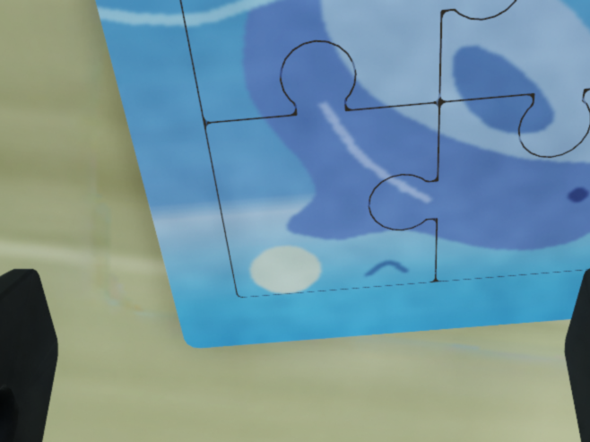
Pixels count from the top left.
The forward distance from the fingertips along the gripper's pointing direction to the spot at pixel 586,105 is 4.7 centimeters.
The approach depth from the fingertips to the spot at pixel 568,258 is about 4.5 centimeters.
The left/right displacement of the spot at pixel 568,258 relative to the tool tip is 5.1 centimeters to the right.
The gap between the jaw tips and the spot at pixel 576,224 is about 7.1 centimeters.
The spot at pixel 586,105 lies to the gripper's right.
